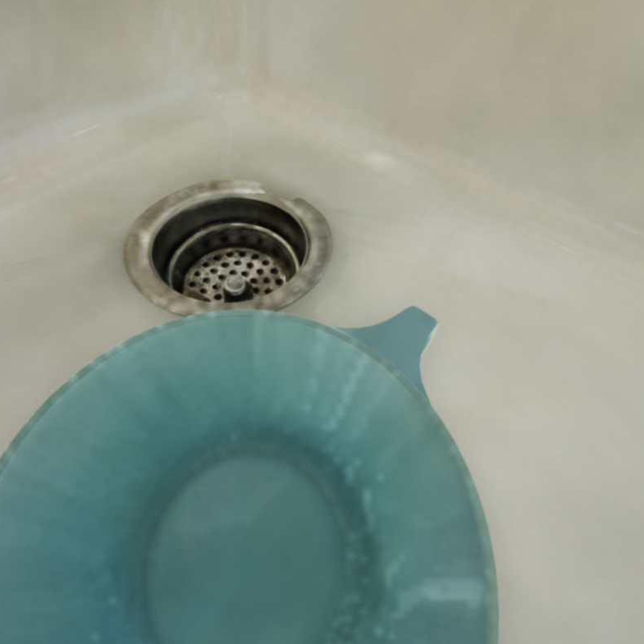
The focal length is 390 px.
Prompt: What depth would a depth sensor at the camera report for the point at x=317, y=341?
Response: 10.7cm.

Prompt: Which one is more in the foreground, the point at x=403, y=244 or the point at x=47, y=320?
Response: The point at x=47, y=320.

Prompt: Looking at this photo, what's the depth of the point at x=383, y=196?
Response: 23.7cm.

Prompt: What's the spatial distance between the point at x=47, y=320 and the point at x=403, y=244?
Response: 18.3cm.

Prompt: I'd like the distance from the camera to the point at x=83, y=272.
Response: 18.7cm.

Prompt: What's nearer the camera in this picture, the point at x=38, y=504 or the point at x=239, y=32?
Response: The point at x=38, y=504.

